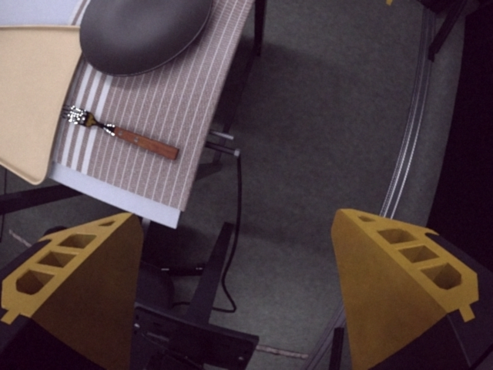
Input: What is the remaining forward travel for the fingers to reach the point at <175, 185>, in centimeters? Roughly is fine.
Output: 19cm
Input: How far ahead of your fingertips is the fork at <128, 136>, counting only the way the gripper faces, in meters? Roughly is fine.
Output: 0.22m
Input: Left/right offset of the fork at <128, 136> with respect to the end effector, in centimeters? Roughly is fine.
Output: 14cm left
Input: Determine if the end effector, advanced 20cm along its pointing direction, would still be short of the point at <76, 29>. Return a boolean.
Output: True
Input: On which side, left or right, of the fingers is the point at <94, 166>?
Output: Left
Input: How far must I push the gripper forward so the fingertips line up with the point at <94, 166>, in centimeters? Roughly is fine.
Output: 22cm
